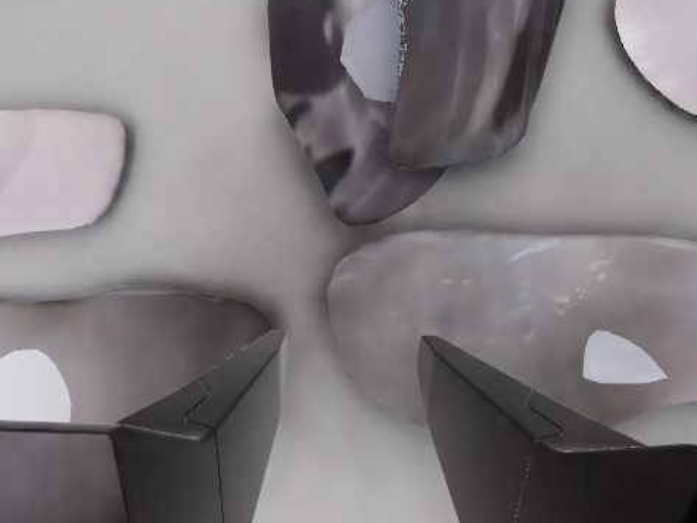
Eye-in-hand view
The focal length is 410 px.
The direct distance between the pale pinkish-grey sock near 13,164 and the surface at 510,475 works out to 14.4 centimeters.
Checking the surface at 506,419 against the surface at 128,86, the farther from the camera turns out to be the surface at 128,86.
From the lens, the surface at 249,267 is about 12.4 centimeters away.
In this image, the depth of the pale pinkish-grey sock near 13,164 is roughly 11.4 centimeters.
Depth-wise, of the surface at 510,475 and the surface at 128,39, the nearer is the surface at 510,475.
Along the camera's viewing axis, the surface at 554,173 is 13.0 centimeters out.
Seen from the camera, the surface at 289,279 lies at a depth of 12.5 centimeters.
